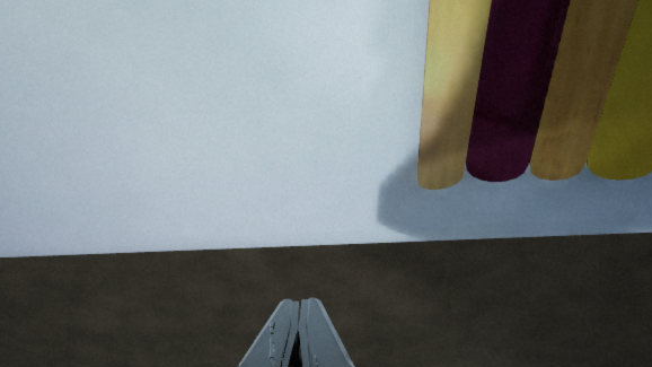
Operator: What's the length of the vector from the long stick seen at (456, 33) to point (633, 67)?
Robot: 3.2 cm
Operator: What's the length of the vector from the magenta stick seen at (514, 61) to the plain natural wood popsicle stick seen at (580, 101)?
Robot: 1.6 cm
Operator: What's the length of the vector from point (548, 37) to point (605, 141)?
Robot: 2.9 cm
